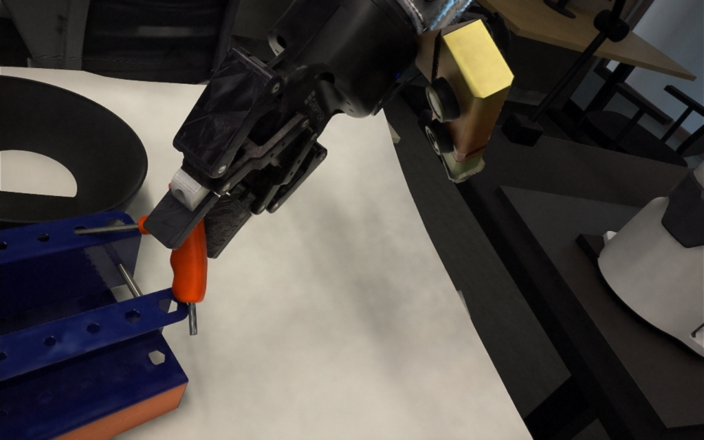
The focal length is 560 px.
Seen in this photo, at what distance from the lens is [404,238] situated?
1.945 feet

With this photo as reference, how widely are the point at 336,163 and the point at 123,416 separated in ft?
1.18

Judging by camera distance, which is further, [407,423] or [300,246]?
[300,246]

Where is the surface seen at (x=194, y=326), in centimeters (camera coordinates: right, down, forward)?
(-9.1, 6.1, 32.4)

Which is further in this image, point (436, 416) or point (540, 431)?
point (540, 431)

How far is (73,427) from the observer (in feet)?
1.00

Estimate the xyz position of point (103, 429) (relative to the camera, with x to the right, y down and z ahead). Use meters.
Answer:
(-0.143, 0.120, 0.325)

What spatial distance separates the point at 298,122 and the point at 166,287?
20.5 cm

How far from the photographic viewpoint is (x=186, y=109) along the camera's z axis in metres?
0.59

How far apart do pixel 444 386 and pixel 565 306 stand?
20.9 cm

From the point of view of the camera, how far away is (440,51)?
0.28m

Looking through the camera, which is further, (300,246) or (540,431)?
(540,431)

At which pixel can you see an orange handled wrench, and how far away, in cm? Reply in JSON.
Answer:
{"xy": [194, 275], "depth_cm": 32.3}

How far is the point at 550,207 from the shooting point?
747 millimetres

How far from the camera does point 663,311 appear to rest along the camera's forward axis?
23.60 inches

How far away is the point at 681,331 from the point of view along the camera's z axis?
0.60 metres

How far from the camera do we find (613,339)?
1.896 feet

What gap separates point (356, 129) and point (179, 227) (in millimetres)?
382
